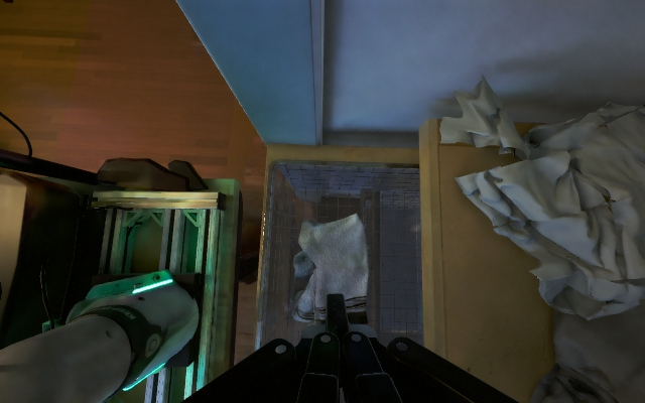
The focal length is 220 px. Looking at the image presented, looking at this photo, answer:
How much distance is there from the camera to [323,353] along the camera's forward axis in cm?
8.7

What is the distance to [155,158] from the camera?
4.622ft

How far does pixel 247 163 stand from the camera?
4.618 ft

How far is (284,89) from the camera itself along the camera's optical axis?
0.973 ft

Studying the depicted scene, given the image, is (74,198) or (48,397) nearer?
(48,397)

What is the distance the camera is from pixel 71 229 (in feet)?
1.45

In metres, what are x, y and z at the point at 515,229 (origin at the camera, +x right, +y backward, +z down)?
(0.255, -0.289, 0.037)

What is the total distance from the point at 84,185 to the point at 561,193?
88.6cm

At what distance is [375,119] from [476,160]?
0.655ft

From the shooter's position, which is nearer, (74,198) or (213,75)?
(74,198)

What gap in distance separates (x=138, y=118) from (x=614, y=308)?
2.06m

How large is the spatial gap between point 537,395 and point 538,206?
10.57 inches

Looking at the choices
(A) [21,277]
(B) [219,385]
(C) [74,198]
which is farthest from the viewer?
(C) [74,198]

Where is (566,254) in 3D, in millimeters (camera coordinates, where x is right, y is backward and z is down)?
(294, -264, 64)

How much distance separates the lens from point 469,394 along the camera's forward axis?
0.07 meters

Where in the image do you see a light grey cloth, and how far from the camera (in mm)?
[544, 182], 254 mm

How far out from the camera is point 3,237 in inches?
13.42

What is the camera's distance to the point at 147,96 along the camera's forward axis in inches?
57.83
